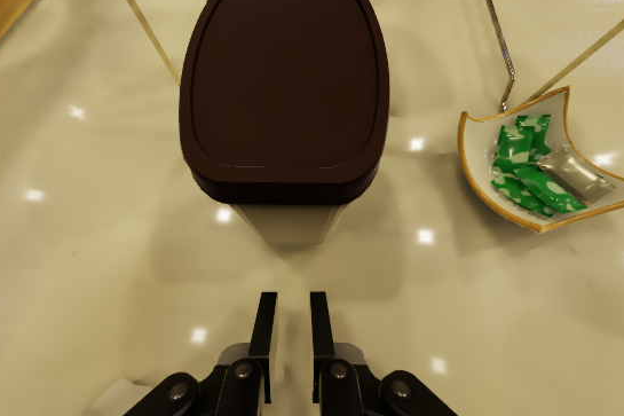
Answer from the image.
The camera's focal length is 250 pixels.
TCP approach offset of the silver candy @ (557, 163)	2.1 inches
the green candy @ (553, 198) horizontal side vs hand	Right
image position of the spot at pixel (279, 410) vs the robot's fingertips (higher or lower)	Lower
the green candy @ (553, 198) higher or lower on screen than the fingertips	Higher
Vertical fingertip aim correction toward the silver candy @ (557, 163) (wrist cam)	Up
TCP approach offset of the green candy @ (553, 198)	1.5 inches
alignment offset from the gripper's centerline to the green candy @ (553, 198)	6.3 inches to the right, 1.9 inches up
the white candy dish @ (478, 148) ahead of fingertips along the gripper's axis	3.0 inches
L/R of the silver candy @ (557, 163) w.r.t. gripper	Right
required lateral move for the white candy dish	Right
